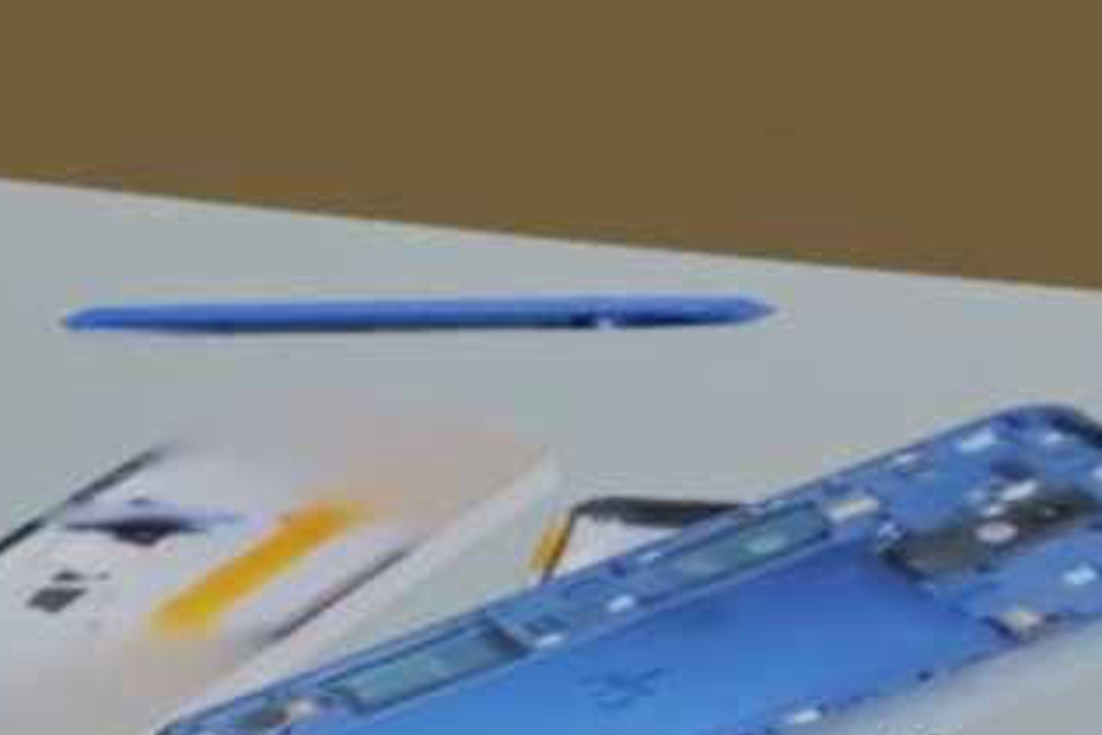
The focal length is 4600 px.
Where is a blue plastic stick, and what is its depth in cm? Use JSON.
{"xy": [708, 313], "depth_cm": 89.0}
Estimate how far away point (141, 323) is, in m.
0.941
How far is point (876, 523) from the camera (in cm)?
75.7
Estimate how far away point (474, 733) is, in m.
0.716
